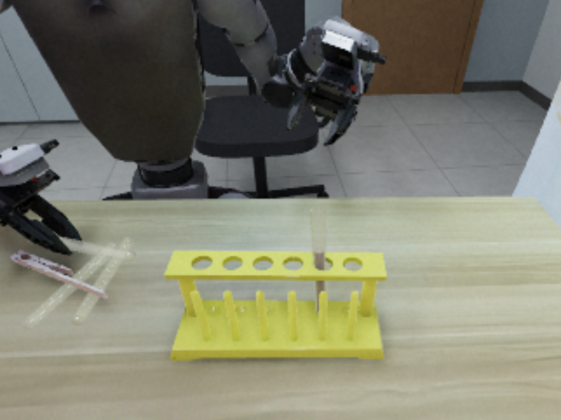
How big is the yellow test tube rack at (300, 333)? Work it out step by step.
Real size ≈ 21.7 cm
Edge pixels: (185, 305), (376, 305)
Apparent size = 376 − 185 = 191 px
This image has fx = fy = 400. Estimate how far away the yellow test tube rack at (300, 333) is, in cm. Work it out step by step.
Depth = focal length × real size / apparent size = 400 × 21.7 / 191 = 45.4 cm
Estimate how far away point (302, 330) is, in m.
0.453
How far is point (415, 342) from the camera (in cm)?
46.7
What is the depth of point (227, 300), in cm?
39.3
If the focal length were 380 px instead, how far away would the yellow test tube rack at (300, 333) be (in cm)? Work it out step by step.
Depth = focal length × real size / apparent size = 380 × 21.7 / 191 = 43.2 cm
